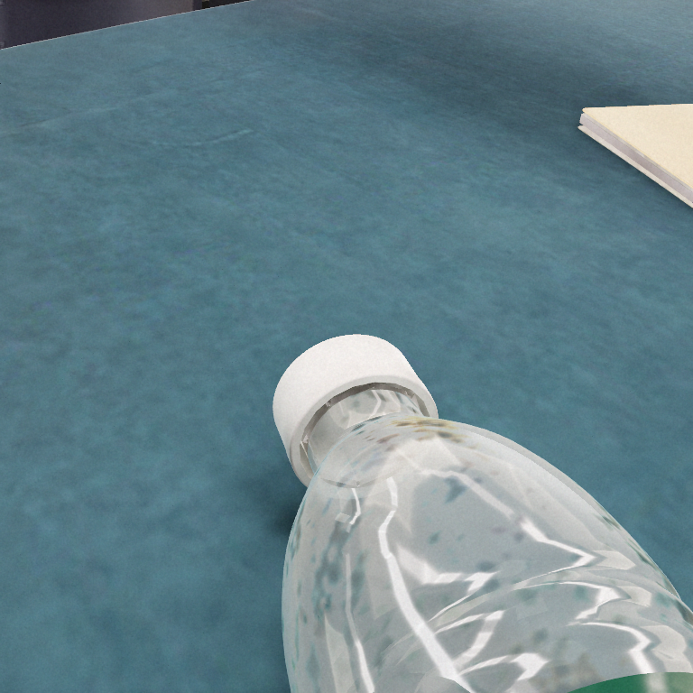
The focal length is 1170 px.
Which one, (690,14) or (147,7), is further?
(147,7)

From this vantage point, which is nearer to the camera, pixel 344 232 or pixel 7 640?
pixel 7 640

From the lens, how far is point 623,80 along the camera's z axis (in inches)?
21.57

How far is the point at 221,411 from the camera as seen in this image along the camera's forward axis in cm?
29.0

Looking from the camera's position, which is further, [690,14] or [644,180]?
[690,14]

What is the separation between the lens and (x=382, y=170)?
427 mm

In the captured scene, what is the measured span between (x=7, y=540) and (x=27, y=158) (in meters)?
0.193

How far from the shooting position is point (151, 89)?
1.534 ft

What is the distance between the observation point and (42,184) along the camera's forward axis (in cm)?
38.5

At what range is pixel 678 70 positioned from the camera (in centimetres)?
57.1

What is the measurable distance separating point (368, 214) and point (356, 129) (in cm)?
7.5

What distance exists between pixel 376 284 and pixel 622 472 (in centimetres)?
10.2

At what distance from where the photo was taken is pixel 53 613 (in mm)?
228

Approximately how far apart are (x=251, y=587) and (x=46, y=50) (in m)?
0.325

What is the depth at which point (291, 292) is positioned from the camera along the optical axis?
1.129ft

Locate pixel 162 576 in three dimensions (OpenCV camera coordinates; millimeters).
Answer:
(-38, 47, 240)

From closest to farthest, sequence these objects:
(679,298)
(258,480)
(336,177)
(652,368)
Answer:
(258,480) < (652,368) < (679,298) < (336,177)

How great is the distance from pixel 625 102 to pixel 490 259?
0.184 m

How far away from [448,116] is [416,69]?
5.6cm

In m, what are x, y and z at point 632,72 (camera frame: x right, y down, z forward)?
(0.137, -0.132, 0.560)

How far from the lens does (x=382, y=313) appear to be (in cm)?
34.0

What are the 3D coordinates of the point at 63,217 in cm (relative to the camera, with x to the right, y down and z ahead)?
(-8.9, -4.0, 36.7)

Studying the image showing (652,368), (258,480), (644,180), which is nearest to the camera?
(258,480)
